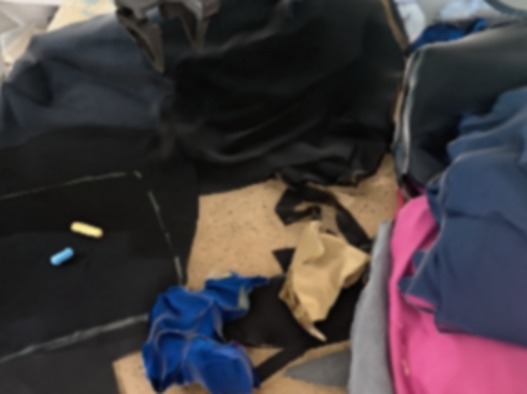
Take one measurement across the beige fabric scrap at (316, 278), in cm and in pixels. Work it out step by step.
Actual size ≈ 10.5 cm
Endpoints: (295, 316), (340, 239)
Apparent size = sqrt((340 - 295)^2 + (316 - 239)^2) = 89 px
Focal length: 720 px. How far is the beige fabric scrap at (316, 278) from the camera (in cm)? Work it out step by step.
Distance from the camera = focal length * actual size / apparent size = 720 * 10.5 / 89 = 84.9 cm
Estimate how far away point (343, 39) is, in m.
1.051
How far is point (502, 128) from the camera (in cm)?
82.5
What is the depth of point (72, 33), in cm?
114.5
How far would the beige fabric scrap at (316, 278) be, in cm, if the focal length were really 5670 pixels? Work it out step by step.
Distance from the camera = focal length * actual size / apparent size = 5670 * 10.5 / 89 = 668.9 cm
